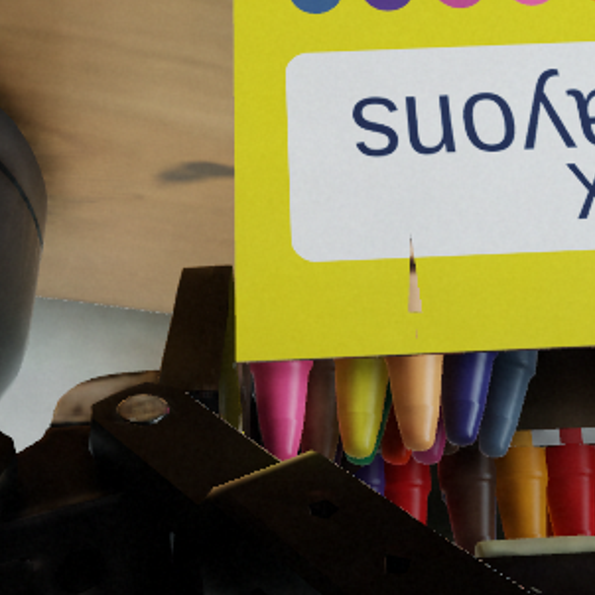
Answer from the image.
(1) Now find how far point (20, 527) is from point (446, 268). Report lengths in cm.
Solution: 5.5cm
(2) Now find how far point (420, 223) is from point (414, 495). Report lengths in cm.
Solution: 3.4cm
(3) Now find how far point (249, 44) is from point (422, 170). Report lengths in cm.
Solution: 2.9cm
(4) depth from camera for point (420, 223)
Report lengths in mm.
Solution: 134mm
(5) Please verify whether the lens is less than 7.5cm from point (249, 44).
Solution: no
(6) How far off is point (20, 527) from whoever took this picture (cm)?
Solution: 10.9cm
